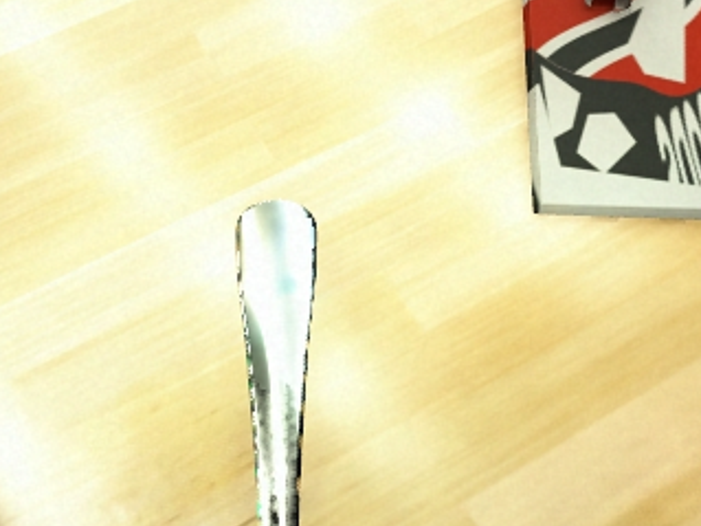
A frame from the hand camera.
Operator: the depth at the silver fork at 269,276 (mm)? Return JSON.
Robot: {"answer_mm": 124}
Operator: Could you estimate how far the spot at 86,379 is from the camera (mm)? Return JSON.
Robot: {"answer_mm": 161}
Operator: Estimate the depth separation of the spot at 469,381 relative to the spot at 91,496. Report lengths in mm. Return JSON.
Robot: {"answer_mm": 33}
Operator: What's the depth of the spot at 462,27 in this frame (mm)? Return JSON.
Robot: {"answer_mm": 238}
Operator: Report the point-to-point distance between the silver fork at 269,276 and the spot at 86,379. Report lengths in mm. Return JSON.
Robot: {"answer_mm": 87}
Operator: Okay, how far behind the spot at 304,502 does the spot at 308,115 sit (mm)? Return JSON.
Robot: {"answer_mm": 53}
